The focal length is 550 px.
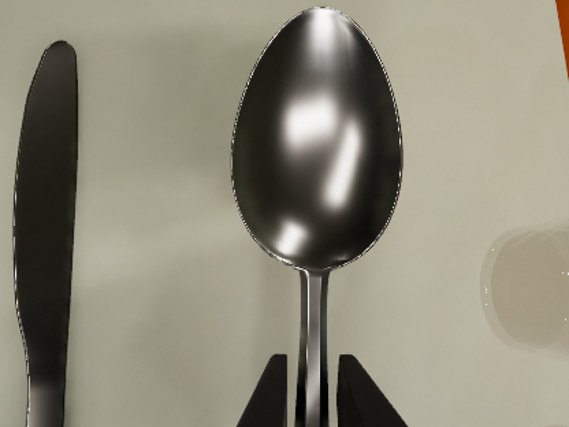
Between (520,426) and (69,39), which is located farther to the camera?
(520,426)

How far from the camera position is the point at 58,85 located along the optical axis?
170mm

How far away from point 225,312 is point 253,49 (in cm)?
9.5

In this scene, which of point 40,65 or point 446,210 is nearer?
point 40,65

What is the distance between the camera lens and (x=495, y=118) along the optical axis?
0.258m

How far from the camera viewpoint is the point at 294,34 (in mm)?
122

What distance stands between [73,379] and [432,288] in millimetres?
142

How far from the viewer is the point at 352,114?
0.422 ft

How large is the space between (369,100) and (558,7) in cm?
67.6

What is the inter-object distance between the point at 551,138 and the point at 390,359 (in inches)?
5.61

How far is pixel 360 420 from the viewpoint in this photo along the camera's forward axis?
8.9 cm

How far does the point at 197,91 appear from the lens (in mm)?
192

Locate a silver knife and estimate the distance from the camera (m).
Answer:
(45,294), 0.161 m

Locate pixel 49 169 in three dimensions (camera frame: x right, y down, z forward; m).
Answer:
(-0.070, -0.013, 0.166)

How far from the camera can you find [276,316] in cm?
19.6

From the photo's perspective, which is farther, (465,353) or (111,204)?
(465,353)

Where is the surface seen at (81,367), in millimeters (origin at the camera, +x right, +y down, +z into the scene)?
(-61, 46, 165)

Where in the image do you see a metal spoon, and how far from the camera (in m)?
[316,86], 0.128 m

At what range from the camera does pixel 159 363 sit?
0.577 feet
